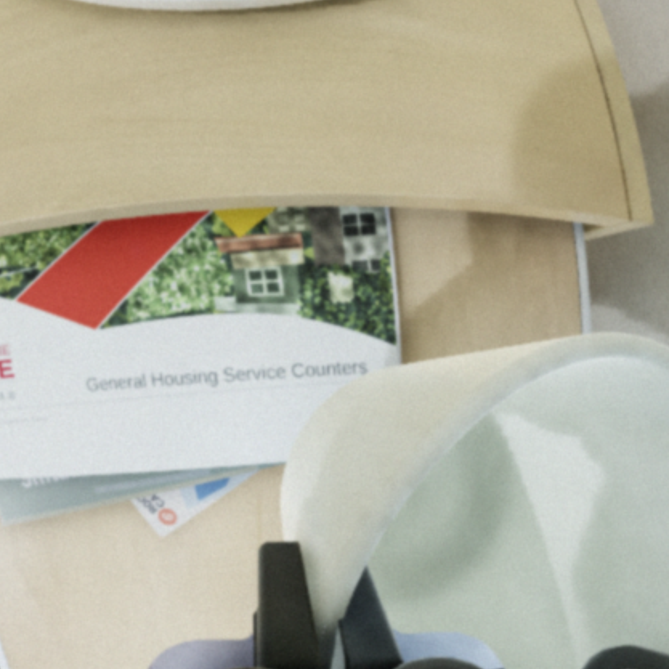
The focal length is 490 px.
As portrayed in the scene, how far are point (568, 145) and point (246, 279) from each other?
0.557ft

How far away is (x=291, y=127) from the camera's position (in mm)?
181

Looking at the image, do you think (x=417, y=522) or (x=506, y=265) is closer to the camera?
(x=417, y=522)

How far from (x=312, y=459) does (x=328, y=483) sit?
0.077 ft

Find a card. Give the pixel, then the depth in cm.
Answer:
[182, 501], 20.0 cm

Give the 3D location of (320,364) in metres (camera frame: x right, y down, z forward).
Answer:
(-0.006, 0.013, 0.210)

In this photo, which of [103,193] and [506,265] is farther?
[506,265]

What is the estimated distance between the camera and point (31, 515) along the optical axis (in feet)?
0.592

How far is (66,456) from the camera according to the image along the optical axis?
0.602ft

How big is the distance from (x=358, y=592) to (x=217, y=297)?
16.1 centimetres

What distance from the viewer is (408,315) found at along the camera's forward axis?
0.228 meters

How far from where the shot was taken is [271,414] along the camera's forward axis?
0.204 metres

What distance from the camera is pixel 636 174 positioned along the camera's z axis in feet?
0.718

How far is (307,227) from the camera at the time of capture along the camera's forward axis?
21.2cm

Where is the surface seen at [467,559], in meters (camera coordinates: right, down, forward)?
(0.047, 0.073, 0.148)

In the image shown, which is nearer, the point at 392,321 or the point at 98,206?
the point at 98,206

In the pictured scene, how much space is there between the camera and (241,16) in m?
0.178

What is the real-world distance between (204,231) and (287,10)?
108 mm

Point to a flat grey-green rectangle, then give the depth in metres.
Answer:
(48, 499), 0.183 metres
